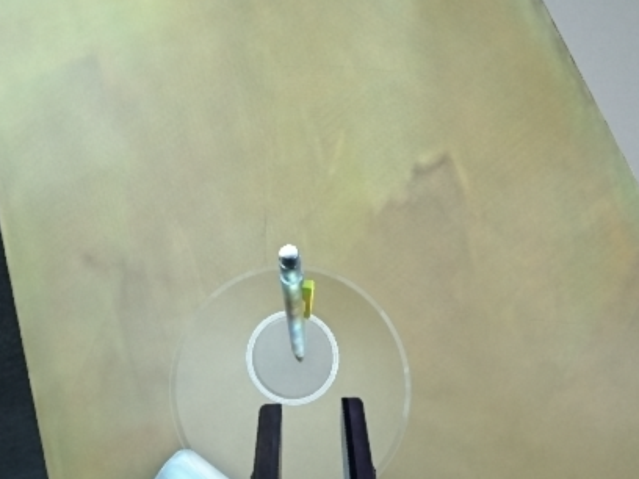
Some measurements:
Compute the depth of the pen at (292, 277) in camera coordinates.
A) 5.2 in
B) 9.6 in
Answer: A) 5.2 in
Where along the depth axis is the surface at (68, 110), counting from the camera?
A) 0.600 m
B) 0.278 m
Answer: B) 0.278 m
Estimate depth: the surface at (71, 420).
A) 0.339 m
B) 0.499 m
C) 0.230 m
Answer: C) 0.230 m
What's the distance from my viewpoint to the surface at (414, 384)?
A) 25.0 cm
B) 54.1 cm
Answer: A) 25.0 cm
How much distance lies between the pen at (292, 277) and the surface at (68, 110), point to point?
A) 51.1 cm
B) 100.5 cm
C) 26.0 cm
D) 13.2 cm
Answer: C) 26.0 cm
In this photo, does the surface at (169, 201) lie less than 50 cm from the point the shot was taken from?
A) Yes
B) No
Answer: A) Yes
